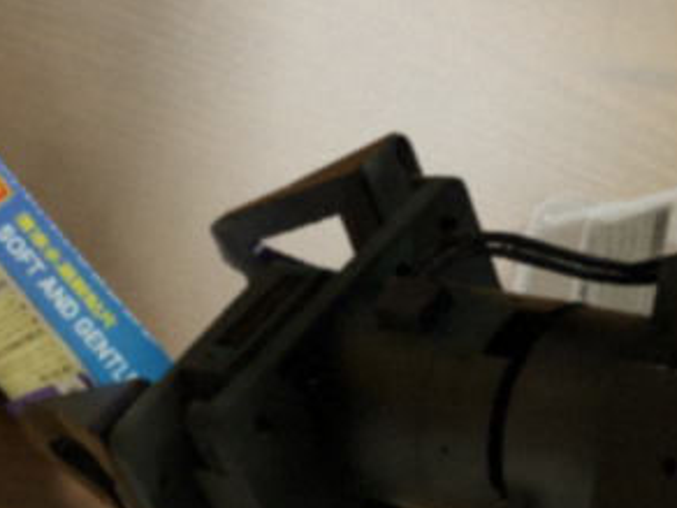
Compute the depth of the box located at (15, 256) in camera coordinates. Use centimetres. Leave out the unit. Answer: 50.0
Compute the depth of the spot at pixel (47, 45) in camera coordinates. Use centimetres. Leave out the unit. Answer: 62.1
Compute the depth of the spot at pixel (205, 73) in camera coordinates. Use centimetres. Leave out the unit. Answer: 64.4
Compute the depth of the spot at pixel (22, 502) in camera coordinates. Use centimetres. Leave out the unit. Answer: 59.1
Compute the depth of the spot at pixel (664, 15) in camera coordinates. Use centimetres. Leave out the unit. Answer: 72.9
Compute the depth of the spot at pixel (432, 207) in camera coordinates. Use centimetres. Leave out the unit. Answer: 44.4
